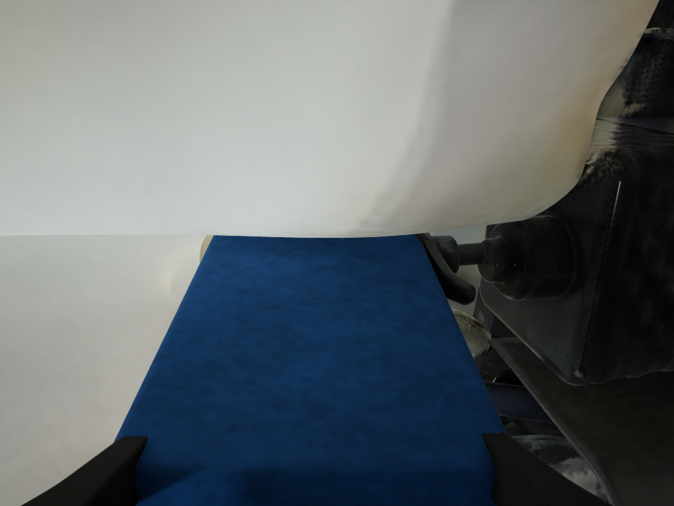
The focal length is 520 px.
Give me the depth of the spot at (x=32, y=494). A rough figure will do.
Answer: 27cm
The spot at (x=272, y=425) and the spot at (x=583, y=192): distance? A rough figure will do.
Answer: 13cm
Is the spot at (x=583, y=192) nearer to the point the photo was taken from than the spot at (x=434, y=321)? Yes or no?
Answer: No
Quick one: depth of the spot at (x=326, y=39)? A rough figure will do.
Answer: 11cm
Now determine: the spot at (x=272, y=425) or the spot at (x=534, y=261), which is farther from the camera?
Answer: The spot at (x=534, y=261)
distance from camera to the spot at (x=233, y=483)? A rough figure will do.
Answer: 9cm
